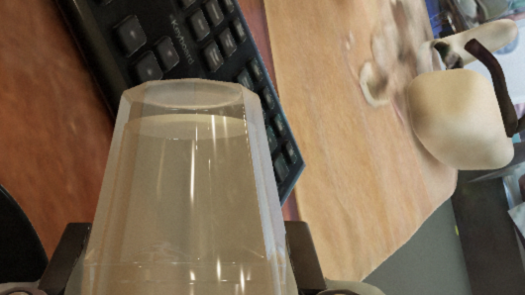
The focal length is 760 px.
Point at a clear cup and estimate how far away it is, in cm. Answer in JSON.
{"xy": [197, 156], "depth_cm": 16.6}
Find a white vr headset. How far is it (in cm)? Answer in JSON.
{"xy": [454, 119], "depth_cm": 81.8}
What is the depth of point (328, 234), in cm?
55.5
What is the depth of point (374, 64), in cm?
78.6
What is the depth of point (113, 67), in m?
0.35
